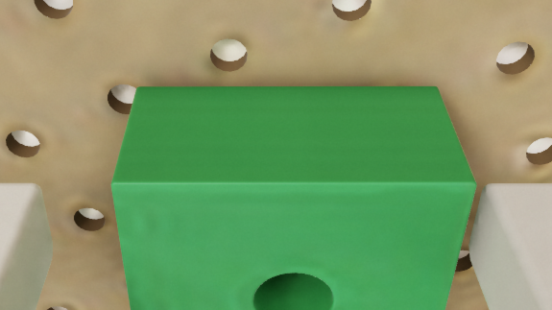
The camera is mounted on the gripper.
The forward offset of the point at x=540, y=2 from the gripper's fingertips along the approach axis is 3 centimeters.
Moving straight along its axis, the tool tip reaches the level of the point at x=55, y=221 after 3 centimeters.
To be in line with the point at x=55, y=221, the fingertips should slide 5 centimeters left.
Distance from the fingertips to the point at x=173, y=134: 2 centimeters.
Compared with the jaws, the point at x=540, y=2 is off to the right.
